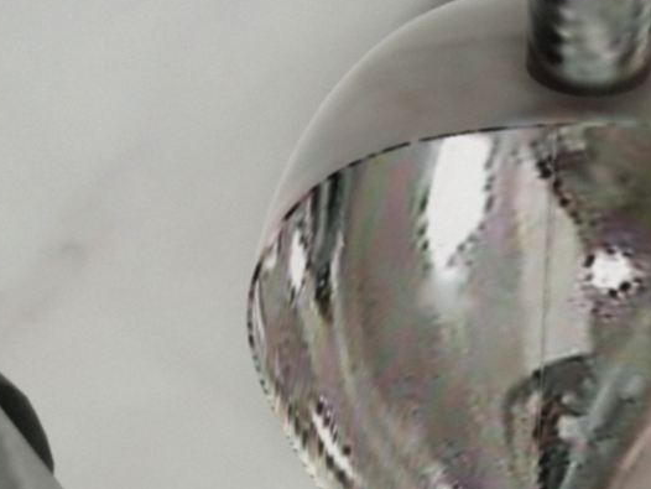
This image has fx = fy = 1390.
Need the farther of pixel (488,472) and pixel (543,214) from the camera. pixel (488,472)
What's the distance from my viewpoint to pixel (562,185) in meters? 0.264 m
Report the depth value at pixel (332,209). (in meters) 0.253 m
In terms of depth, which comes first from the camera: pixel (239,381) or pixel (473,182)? pixel (473,182)
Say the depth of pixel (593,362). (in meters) 0.297 m
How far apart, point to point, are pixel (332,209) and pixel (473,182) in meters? 0.029 m
